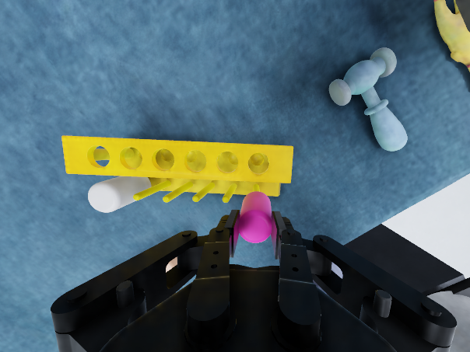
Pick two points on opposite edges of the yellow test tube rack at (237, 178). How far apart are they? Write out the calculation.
True size ~ 22.6 cm
Edges: (65, 166), (290, 176)
Size in the image = sqrt((290 - 65)**2 + (176 - 166)**2) = 225 px
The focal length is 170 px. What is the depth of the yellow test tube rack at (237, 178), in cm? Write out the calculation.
Distance = focal length * true size / size in the image = 170 * 22.6 / 225 = 17.1 cm
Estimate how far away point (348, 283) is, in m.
0.08
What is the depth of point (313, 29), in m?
0.23
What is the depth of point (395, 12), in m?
0.23
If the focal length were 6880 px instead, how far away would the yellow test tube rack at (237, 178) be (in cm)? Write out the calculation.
Distance = focal length * true size / size in the image = 6880 * 22.6 / 225 = 691.1 cm
